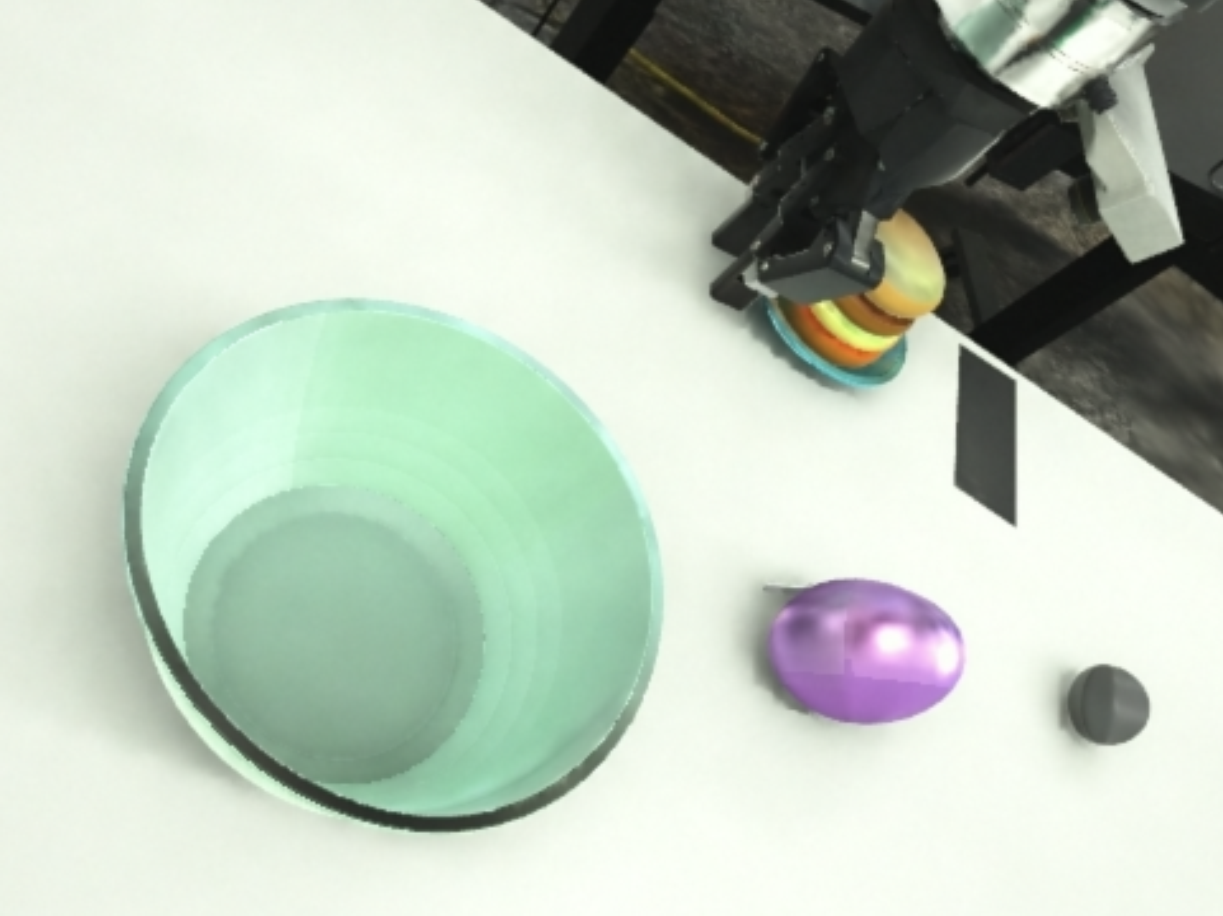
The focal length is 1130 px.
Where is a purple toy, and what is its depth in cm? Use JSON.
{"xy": [883, 662], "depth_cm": 43.6}
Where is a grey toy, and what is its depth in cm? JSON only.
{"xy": [1122, 716], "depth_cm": 54.4}
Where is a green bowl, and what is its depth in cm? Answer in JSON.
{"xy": [415, 527], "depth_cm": 41.0}
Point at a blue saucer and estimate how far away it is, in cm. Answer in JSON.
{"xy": [883, 367], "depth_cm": 59.1}
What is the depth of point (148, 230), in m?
0.41
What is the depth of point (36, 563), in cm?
34.2
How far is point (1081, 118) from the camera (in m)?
0.45
